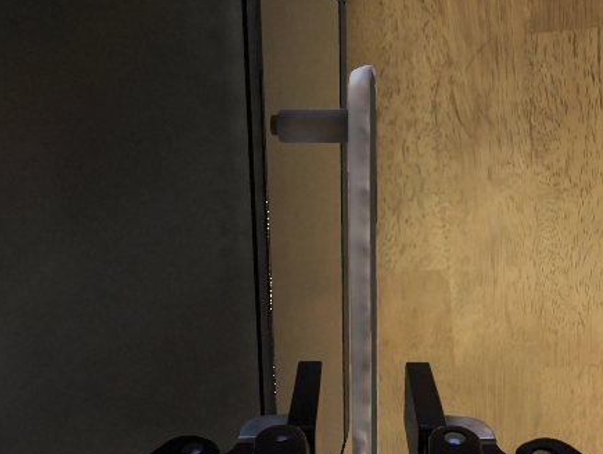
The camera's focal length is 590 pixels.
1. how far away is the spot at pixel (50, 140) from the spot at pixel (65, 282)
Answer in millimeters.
Close to 50 mm.
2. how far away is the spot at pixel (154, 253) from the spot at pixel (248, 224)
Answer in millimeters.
Close to 35 mm.
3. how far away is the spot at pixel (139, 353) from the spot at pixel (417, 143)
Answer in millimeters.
Close to 245 mm.
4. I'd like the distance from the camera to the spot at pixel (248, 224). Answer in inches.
It's about 8.2 in away.
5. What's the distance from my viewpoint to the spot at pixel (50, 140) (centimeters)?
I'd say 20.7 cm.
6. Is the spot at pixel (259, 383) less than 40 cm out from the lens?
yes
